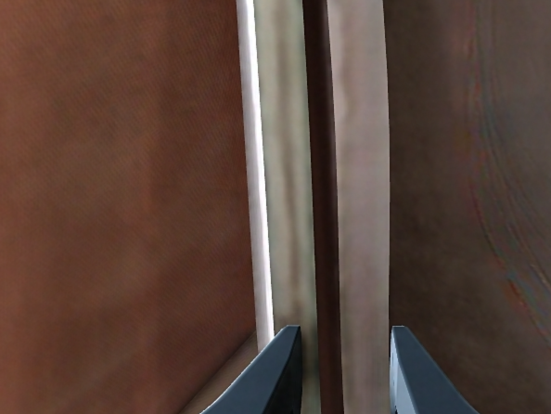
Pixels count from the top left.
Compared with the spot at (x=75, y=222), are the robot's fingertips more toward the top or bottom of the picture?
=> The robot's fingertips are closer to the bottom edge than the spot at (x=75, y=222).
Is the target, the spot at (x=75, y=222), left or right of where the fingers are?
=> Left!
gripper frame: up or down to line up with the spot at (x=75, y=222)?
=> It's down in the gripper's frame.
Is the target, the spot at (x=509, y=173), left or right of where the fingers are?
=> Right!
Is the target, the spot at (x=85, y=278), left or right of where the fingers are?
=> Left!
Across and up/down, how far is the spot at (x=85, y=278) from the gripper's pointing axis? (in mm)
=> The in-plane displacement from the gripper axis to the spot at (x=85, y=278) amounts to 120 mm left and 75 mm down.
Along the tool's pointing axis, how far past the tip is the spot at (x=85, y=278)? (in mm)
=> 131 mm.
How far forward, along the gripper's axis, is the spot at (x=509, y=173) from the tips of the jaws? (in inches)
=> Around 6.2 in to go.
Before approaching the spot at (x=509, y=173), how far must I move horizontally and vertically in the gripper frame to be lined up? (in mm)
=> It's 72 mm right and 34 mm down in the gripper's frame.
